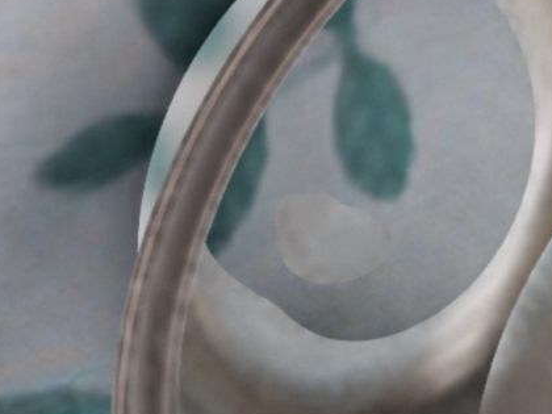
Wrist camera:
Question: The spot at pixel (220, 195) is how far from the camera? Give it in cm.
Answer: 15.8 cm

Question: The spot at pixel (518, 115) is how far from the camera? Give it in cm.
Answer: 24.0 cm

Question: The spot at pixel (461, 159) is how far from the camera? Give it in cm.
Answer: 23.6 cm

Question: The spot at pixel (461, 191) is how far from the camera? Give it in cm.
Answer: 23.9 cm

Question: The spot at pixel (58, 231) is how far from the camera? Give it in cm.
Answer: 20.2 cm

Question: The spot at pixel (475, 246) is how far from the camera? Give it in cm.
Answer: 24.6 cm

